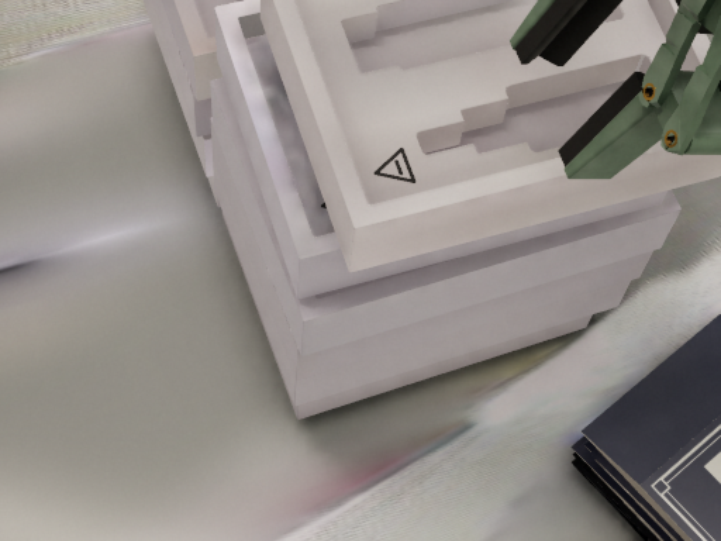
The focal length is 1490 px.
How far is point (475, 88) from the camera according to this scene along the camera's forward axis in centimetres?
63.2

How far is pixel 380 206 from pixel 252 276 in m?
0.193

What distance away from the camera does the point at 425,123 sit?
62.3 cm

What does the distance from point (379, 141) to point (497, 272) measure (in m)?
0.095

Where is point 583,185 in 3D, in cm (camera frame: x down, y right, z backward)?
(-3.5, 9.1, -60.9)

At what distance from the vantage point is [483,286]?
2.240ft

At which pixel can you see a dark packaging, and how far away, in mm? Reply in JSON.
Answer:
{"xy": [676, 536], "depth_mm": 738}

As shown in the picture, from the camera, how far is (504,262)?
2.186 ft

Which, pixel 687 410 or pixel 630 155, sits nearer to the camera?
pixel 630 155

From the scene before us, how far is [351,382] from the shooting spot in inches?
29.63

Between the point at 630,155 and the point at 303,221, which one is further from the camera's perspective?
the point at 303,221

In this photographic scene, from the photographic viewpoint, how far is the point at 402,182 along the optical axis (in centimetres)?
60.9

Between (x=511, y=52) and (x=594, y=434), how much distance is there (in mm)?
216

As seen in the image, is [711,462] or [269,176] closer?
[269,176]

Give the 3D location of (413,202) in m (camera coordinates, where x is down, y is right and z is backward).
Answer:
(-0.027, 0.021, -0.585)

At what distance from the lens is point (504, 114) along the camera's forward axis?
65.0 cm

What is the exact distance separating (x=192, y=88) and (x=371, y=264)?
180mm

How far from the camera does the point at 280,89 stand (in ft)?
2.209
